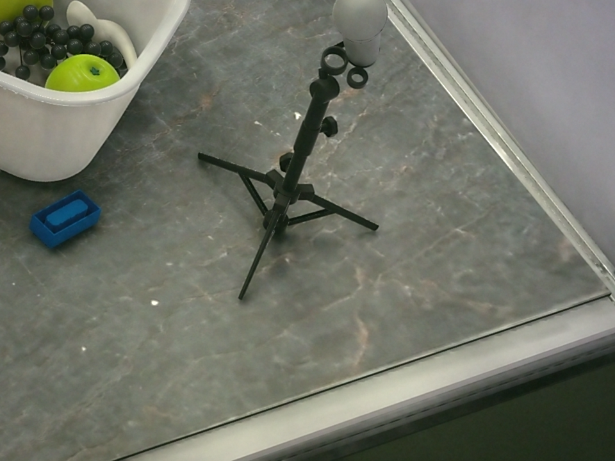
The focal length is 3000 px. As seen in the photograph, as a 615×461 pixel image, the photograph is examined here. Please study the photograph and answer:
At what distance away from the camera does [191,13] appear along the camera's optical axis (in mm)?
3167

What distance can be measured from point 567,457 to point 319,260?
1.038m

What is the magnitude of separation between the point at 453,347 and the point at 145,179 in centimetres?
34.9

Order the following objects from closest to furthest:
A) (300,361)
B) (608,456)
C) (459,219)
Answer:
(300,361)
(459,219)
(608,456)

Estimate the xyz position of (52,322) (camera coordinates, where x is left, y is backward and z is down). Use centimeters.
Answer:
(24.0, -282.4, 8.7)

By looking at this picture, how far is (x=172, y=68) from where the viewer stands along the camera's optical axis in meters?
3.102

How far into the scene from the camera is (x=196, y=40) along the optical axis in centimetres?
314.0

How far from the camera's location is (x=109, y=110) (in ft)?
9.493

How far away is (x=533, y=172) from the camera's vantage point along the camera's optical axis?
315.8cm

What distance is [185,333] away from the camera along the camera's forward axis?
9.377 ft

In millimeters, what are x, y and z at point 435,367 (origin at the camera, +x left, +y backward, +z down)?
(-125, -2918, 134)

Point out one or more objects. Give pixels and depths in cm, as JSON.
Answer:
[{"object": "blue brick", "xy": [52, 226], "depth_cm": 287.7}, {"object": "black tripod", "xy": [311, 127], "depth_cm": 286.3}, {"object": "black grapes", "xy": [40, 38], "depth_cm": 299.4}, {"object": "grey microphone", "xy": [357, 24], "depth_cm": 266.3}]

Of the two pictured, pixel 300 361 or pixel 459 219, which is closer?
pixel 300 361

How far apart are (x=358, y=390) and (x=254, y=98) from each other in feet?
1.264

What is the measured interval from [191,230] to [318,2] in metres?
0.393

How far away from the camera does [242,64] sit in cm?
313.4

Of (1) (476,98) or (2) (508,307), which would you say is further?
(1) (476,98)

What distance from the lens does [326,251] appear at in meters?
2.981
